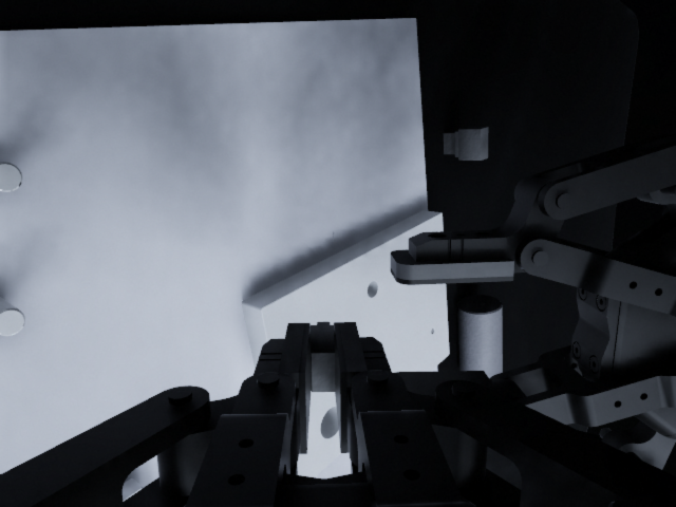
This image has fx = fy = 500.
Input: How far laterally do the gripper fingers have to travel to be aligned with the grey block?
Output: It comes to 9.5 centimeters to the right.
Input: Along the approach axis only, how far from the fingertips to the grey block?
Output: Estimated 19.1 centimeters.
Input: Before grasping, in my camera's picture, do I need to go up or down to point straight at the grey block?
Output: The gripper should go up.
